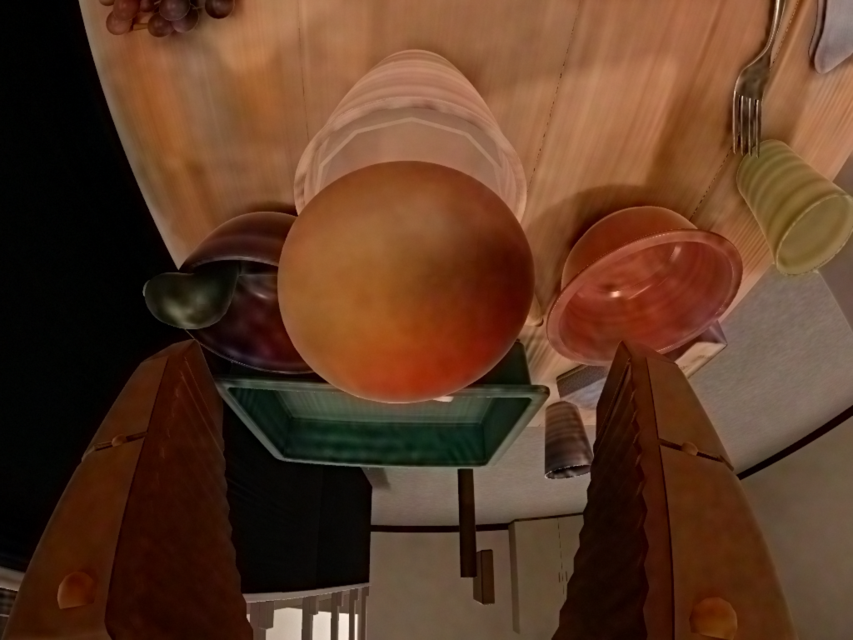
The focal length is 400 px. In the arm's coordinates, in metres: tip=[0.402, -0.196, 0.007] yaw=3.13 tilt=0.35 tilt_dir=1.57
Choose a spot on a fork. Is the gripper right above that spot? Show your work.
Fork: pixel (758, 73)
Where the gripper would land: (410, 201)
Gap right in the image ≈ 0.221 m
Gap up in the image ≈ 0.051 m
Image right, in the arm's axes = (cos(yaw), sin(yaw)) = (cos(3.13), sin(3.13)) = (-1.000, 0.012)
Image up, in the arm's axes = (-sin(yaw), cos(yaw)) = (-0.012, -1.000)
Move = gap right · image right + gap up · image up = 0.221 · (-1.000, 0.012) + 0.051 · (-0.012, -1.000) = (-0.222, -0.048) m
Target = tip + move = (0.402, -0.196) + (-0.222, -0.048) = (0.180, -0.244) m
Distance to move = √((-0.222)² + (-0.048)²) = 0.227 m
Lined up (within 0.02 m)? 0.227 ≥ 0.02, so no
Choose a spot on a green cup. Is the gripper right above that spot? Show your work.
Green cup: pixel (804, 241)
Where the gripper would land: (410, 201)
Gap right in the image ≈ 0.300 m
Gap up in the image ≈ -0.047 m
Image right, in the arm's axes = (cos(yaw), sin(yaw)) = (cos(3.13), sin(3.13)) = (-1.000, 0.012)
Image up, in the arm's axes = (-sin(yaw), cos(yaw)) = (-0.012, -1.000)
Move = gap right · image right + gap up · image up = 0.300 · (-1.000, 0.012) + (-0.047) · (-0.012, -1.000) = (-0.299, 0.051) m
Target = tip + move = (0.402, -0.196) + (-0.299, 0.051) = (0.103, -0.145) m
Distance to move = √((-0.299)² + 0.051²) = 0.303 m
Lined up (within 0.02 m)? 0.303 ≥ 0.02, so no
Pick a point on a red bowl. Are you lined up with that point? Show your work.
Red bowl: pixel (621, 287)
Where the gripper would land: (410, 201)
Gap right in the image ≈ 0.183 m
Gap up in the image ≈ -0.167 m
Image right, in the arm's axes = (cos(yaw), sin(yaw)) = (cos(3.13), sin(3.13)) = (-1.000, 0.012)
Image up, in the arm's axes = (-sin(yaw), cos(yaw)) = (-0.012, -1.000)
Move = gap right · image right + gap up · image up = 0.183 · (-1.000, 0.012) + (-0.167) · (-0.012, -1.000) = (-0.181, 0.169) m
Target = tip + move = (0.402, -0.196) + (-0.181, 0.169) = (0.221, -0.027) m
Distance to move = √((-0.181)² + 0.169²) = 0.248 m
Lined up (within 0.02 m)? 0.248 ≥ 0.02, so no
